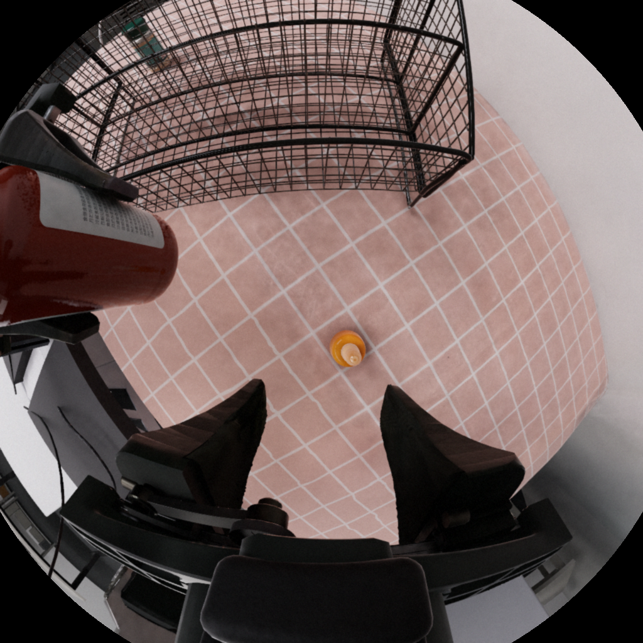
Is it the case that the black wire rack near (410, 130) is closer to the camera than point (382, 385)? Yes
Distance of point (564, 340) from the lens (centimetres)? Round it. 25 cm
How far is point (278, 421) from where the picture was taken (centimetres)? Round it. 25 cm
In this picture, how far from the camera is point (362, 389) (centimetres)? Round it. 25 cm
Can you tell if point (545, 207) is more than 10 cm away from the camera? Yes
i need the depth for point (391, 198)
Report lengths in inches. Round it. 9 in
